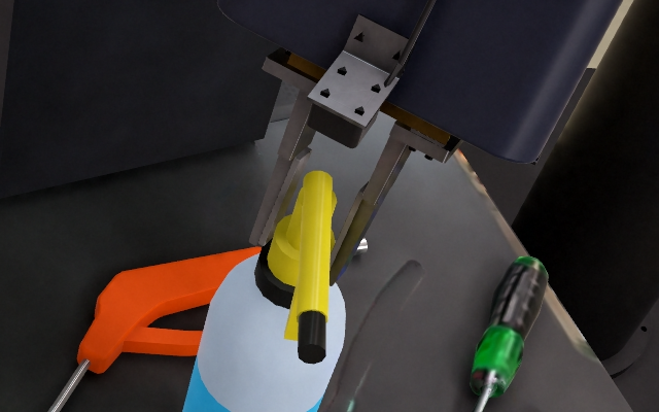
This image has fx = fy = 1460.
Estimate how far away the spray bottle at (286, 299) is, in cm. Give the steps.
Real size ≈ 6.4 cm
Endpoints: (221, 283), (345, 315)
Apparent size = √((345 - 221)² + (315 - 283)²) = 128 px
Depth = focal length × real size / apparent size = 1460 × 6.4 / 128 = 73.0 cm
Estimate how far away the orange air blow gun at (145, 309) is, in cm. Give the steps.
Real size ≈ 6.1 cm
Endpoints: (129, 269), (165, 355)
Apparent size = √((165 - 129)² + (355 - 269)²) = 93 px
Depth = focal length × real size / apparent size = 1460 × 6.1 / 93 = 95.8 cm
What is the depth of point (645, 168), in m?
1.220
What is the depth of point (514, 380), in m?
0.993
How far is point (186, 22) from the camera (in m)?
0.915
